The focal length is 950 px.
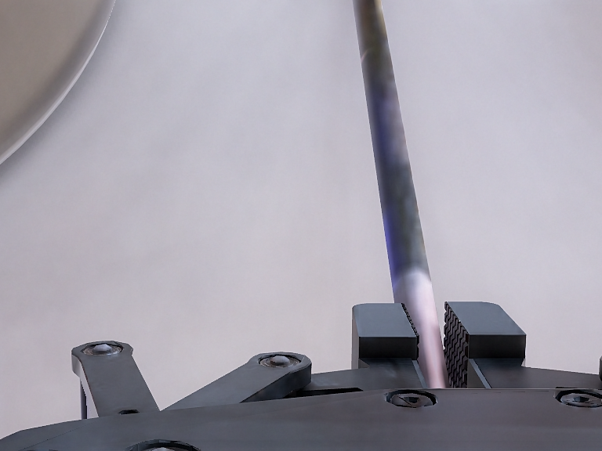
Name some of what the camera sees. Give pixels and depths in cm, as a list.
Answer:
- long thin utensil (404, 285): 14.9 cm

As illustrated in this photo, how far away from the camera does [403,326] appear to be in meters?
0.128

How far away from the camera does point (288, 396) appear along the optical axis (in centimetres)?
11.0

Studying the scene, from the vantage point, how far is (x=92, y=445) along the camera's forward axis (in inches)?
3.10

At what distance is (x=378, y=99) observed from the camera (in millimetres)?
196

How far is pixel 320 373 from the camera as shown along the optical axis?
0.384 ft

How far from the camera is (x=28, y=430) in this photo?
82 millimetres

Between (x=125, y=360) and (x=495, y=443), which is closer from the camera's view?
(x=495, y=443)

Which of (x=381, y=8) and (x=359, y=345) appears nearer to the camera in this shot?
(x=359, y=345)

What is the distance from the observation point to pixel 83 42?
10.11 inches

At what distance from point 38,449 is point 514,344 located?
6.7 centimetres

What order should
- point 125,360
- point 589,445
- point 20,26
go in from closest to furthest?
point 589,445
point 125,360
point 20,26

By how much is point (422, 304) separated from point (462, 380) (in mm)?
19

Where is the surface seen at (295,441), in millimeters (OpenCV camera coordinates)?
(0, 18, 80)

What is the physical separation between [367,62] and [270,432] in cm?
14.2

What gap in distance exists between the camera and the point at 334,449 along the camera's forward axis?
78mm

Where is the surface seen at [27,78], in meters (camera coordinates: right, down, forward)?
(-0.069, -0.037, 0.237)
